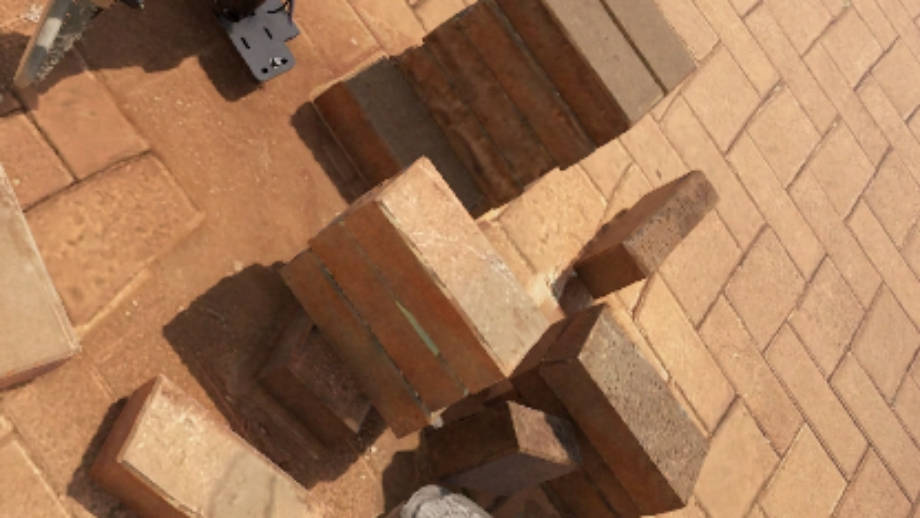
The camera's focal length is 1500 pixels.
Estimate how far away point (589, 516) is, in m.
1.593
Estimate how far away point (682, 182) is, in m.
1.844
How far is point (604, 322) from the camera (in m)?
1.520
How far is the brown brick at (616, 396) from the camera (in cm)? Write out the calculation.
Real size: about 21.4 cm
Endpoints: (564, 323), (689, 498)
Apparent size = sqrt((689 - 564)^2 + (498 - 323)^2) = 215 px
Distance = focal length * real size / apparent size = 1500 * 21.4 / 215 = 149.3 cm
